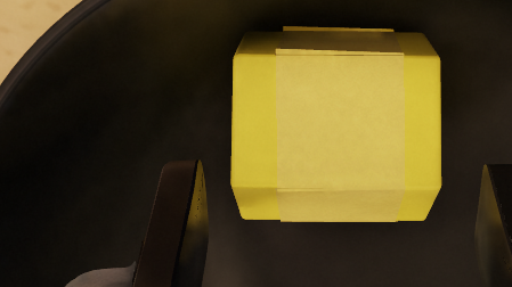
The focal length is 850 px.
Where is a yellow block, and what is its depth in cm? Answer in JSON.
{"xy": [359, 123], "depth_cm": 15.9}
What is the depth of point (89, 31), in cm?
14.6
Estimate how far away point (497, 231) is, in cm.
15.0
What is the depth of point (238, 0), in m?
0.175
